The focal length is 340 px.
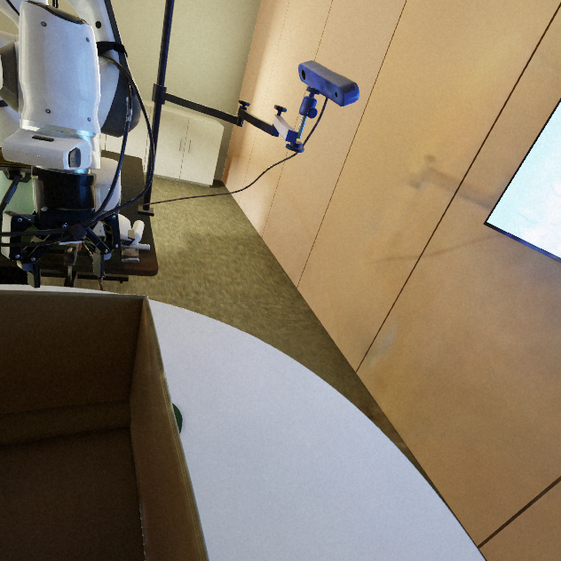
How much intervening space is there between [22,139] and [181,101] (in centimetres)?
75.2

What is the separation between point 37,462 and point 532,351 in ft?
4.600

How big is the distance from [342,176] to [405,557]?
6.735 ft

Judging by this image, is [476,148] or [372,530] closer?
[372,530]

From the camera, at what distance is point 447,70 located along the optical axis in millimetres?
1552

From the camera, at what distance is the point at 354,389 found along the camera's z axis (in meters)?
1.861

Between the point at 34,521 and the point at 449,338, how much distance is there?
1.473 m

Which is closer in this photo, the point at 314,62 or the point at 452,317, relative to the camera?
the point at 314,62

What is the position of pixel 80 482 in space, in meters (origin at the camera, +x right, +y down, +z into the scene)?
(-0.265, 0.267, 0.446)

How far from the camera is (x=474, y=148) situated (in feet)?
4.633

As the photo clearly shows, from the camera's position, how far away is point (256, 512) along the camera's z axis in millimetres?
487

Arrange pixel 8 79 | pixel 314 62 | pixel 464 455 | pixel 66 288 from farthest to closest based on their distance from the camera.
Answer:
pixel 464 455 → pixel 66 288 → pixel 314 62 → pixel 8 79

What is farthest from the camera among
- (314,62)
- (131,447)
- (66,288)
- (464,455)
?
(464,455)

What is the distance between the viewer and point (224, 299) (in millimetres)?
2227

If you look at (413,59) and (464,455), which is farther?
(413,59)

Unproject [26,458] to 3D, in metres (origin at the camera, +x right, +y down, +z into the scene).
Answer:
(-0.340, 0.238, 0.451)

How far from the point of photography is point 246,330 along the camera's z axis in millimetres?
2017

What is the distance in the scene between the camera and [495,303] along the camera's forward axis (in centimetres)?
129.5

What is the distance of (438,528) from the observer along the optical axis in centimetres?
54.9

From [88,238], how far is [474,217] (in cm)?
141.8

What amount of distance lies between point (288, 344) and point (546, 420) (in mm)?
1230

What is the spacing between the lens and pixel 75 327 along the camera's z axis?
1.308 ft

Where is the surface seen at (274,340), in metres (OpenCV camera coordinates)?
(-0.035, 0.360, 2.018)
